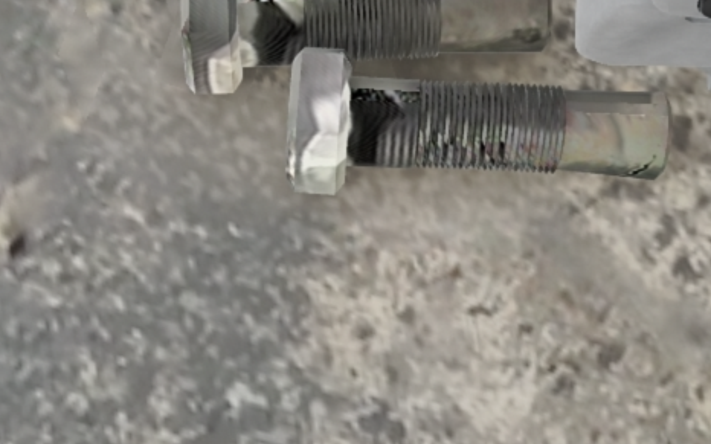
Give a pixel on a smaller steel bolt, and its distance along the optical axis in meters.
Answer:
(517, 116), 0.710 meters

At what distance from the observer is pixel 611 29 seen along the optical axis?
37.8cm

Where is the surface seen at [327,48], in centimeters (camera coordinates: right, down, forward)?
(-1.5, -9.4, 73.5)

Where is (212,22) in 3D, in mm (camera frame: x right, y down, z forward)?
(-75, -105, 709)

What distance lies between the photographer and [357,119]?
2.312ft

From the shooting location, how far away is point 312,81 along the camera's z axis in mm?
695

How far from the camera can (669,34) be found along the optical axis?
1.284ft

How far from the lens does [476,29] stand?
2.421 feet

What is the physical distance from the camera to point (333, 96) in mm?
693

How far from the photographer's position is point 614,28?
377mm

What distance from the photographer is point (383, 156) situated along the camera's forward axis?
0.714 metres
